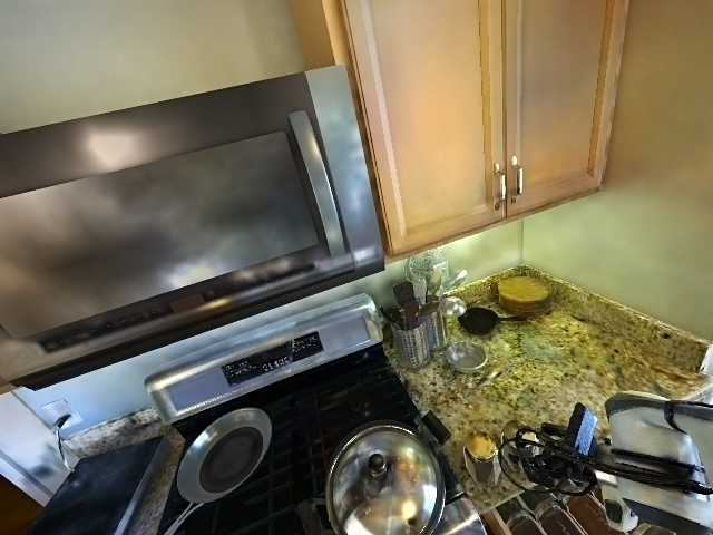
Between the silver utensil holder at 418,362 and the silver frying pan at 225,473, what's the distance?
693 mm
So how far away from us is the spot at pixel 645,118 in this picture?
721 mm
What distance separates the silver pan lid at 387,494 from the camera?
567 mm
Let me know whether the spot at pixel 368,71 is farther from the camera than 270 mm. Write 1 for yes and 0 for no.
1
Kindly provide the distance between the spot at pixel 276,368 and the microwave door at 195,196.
646 mm
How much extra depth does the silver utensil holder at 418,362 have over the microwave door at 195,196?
557 mm
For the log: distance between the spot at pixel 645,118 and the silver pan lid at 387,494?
1104 mm
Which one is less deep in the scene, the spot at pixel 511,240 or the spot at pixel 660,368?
the spot at pixel 660,368
